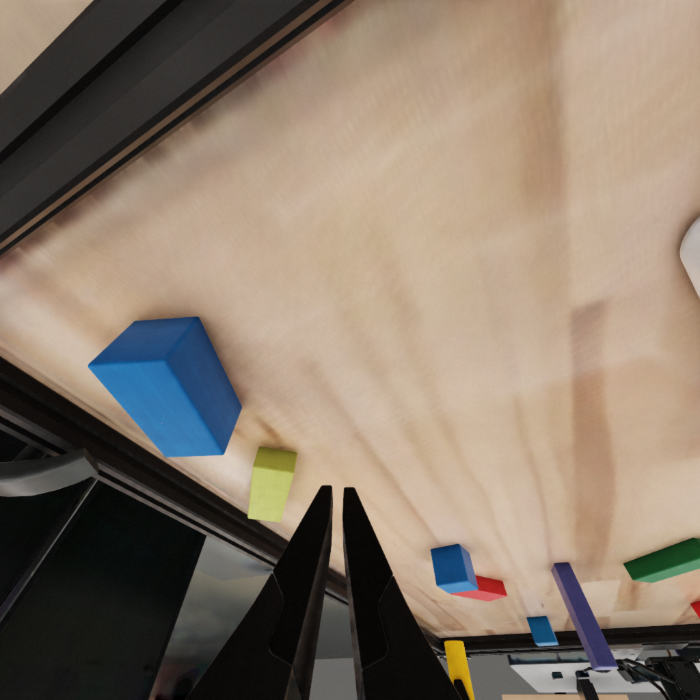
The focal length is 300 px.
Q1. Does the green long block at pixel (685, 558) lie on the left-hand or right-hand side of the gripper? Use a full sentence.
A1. With respect to the fingers, the green long block at pixel (685, 558) is located on the right.

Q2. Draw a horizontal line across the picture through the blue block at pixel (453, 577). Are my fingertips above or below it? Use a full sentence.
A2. In the picture, the fingertips are above the blue block at pixel (453, 577).

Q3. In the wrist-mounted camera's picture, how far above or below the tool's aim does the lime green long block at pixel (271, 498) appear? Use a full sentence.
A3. The TCP, moving up or down in the tool frame to center on the lime green long block at pixel (271, 498), needs to go 9.1 cm down.

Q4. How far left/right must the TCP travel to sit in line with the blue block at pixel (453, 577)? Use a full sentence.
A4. To be in line with the blue block at pixel (453, 577), the fingertips should slide 9.8 cm right.

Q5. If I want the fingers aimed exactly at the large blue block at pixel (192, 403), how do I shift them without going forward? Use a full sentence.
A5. The sideways and vertical offset from the gripper's axis to the large blue block at pixel (192, 403) is 5.9 cm left and 2.0 cm up.

